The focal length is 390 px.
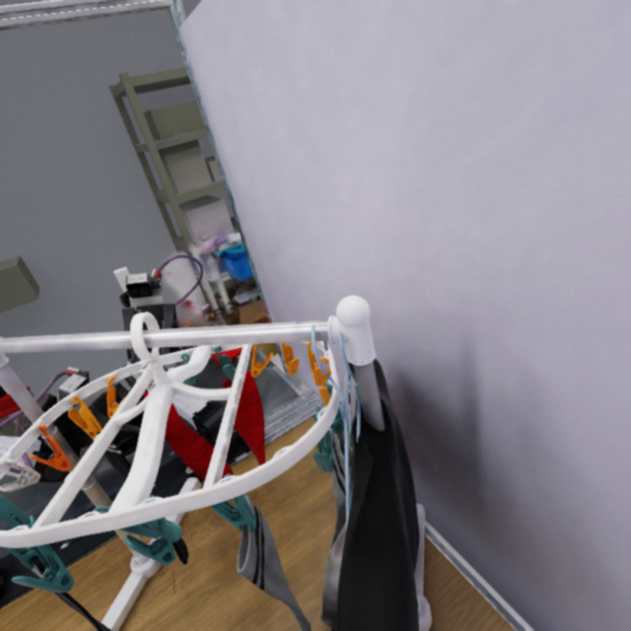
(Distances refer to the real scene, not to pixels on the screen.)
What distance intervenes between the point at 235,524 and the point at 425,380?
1.144 feet

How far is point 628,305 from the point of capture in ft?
0.97

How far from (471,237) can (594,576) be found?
1.397 ft

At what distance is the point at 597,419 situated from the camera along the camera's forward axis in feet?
1.18

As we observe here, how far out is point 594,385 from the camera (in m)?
0.35

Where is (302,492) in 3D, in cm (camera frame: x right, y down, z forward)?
(-3.0, 39.3, 85.5)

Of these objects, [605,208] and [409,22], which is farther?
[409,22]

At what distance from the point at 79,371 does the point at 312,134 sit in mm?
560

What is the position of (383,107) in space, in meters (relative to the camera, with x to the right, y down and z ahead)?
(0.075, -0.230, 0.427)

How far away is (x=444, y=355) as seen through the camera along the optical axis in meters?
0.52

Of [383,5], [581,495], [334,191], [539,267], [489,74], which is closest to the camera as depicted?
[489,74]

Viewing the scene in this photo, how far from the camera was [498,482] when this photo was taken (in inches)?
21.22

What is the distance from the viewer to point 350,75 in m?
0.45

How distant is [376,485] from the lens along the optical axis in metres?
0.36

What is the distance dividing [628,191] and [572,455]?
277 mm

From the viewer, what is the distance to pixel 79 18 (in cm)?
77.1

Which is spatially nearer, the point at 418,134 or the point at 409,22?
the point at 409,22
